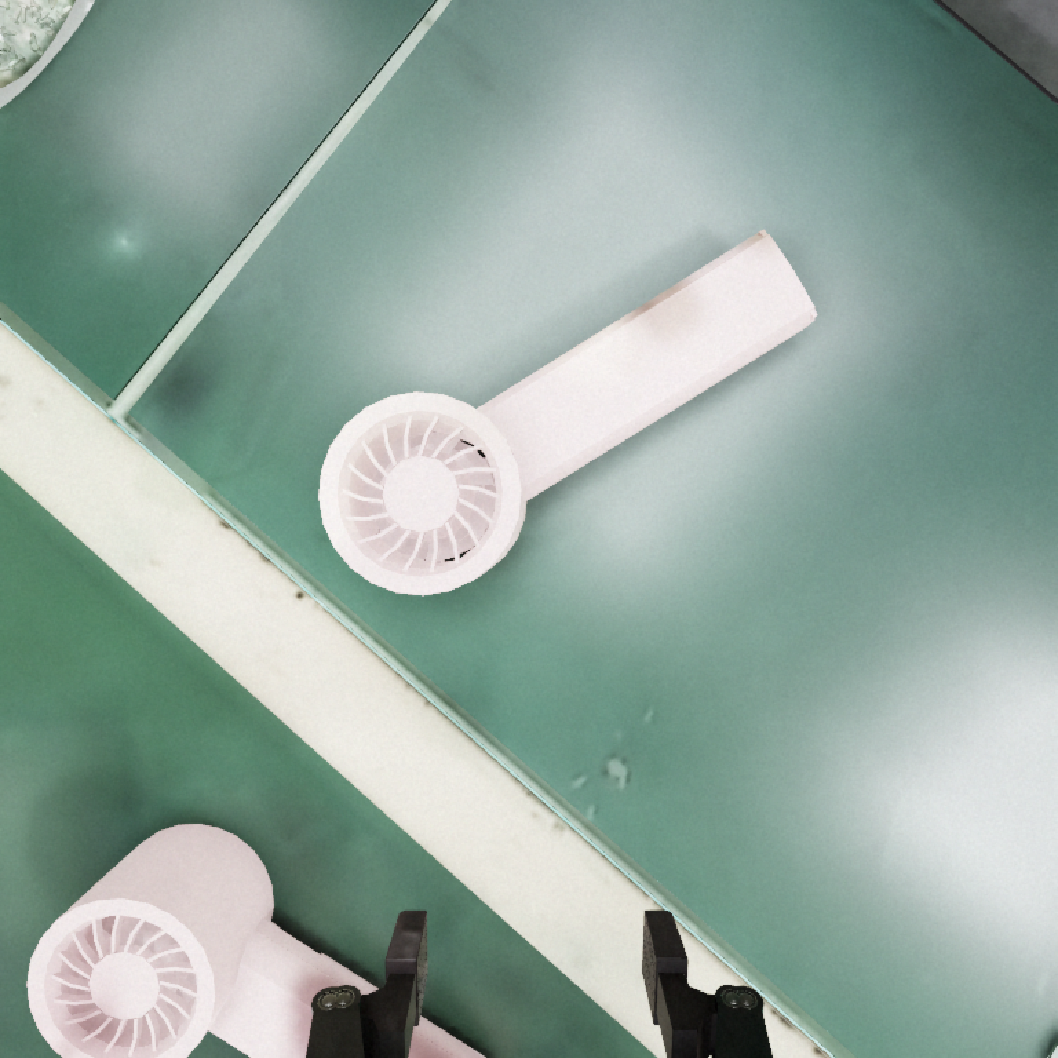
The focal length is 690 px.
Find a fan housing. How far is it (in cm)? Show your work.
Pixel: (380, 486)
Edge pixels: (328, 535), (816, 313)
Size in the image = sqrt((816 - 328)**2 + (535 - 313)**2) = 536 px
Actual size ~ 16.8 cm
Depth = focal length * actual size / size in the image = 690 * 16.8 / 536 = 21.6 cm
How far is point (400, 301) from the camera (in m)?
0.25
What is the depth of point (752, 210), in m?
0.24
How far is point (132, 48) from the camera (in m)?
0.25
